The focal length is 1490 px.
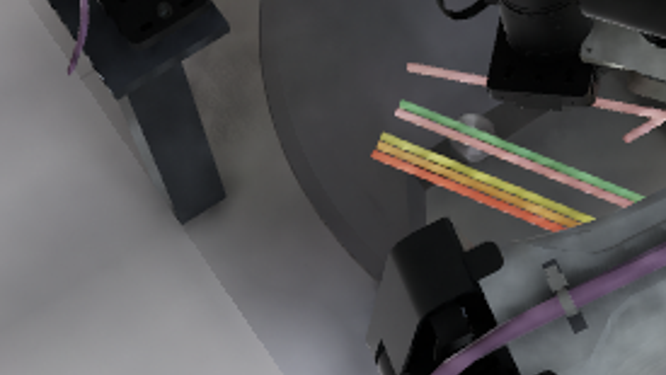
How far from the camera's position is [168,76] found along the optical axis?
1297 mm

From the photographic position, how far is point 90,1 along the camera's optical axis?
1.16 metres

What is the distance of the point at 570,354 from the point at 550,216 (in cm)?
55.4

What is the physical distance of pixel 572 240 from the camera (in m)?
0.52

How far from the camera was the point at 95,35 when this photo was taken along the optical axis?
1.14 metres

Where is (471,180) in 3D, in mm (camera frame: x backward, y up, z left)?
(-1067, 5, -99)

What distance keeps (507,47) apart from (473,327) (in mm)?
451

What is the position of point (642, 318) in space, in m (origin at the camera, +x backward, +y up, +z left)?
(-0.501, -0.044, -0.104)

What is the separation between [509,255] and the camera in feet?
1.71

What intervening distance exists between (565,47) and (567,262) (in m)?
0.44

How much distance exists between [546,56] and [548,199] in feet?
0.49

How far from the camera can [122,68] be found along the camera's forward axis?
3.697 feet

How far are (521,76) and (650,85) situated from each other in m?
0.08

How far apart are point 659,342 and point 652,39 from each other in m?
0.40

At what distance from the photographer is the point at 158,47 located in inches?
44.59

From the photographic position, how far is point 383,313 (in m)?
0.57

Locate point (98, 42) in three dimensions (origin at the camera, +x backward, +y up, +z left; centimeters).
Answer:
(-113.8, 11.0, 17.9)

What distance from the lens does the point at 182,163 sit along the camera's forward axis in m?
1.43
